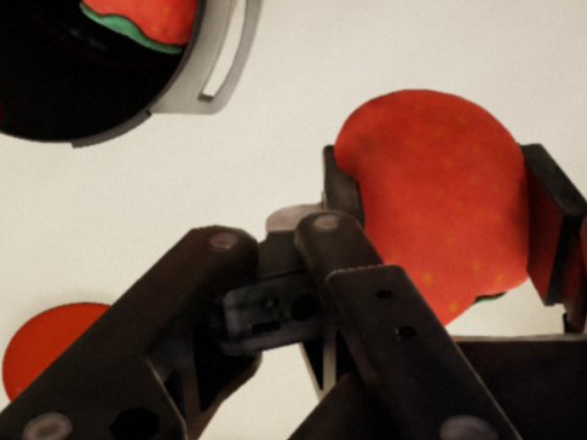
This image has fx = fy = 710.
* **deeper object, the point at (271, 50) vs the point at (22, 429):** point at (271, 50)
* **true distance the point at (102, 346) to the point at (174, 90) (centimeters):** 14.9
* **the point at (218, 172) depth (from camera) (centimeters):** 34.6
* **depth margin the point at (174, 90) over the point at (102, 346) (centimeters):** 13.6
